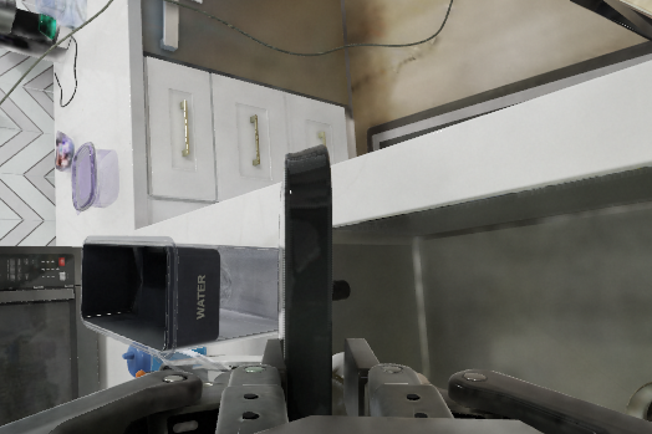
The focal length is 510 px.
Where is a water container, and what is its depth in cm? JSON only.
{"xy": [125, 286], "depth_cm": 80.1}
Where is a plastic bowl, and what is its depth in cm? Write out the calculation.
Position in the image: (103, 174)
Opposite edges: (102, 207), (108, 149)
Size in the image = √((108 − 102)² + (207 − 149)²) = 58 px
Actual size ≈ 15.3 cm
Depth = focal length × actual size ÷ size in the image = 510 × 15.3 ÷ 58 = 134.5 cm
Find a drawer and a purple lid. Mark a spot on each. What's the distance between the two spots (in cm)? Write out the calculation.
Drawer: pixel (178, 156), depth ≈ 135.0 cm
Purple lid: pixel (83, 159), depth ≈ 133.4 cm
Offset across the image ≈ 24.5 cm
Depth offset = 135.0 − 133.4 = 1.6 cm
Distance = √(offset across the image² + depth offset²) = √(24.5² + 1.6²) = 24.6 cm
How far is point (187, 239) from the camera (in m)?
1.025
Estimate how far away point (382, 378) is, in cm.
11.5
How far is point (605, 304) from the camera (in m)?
0.660
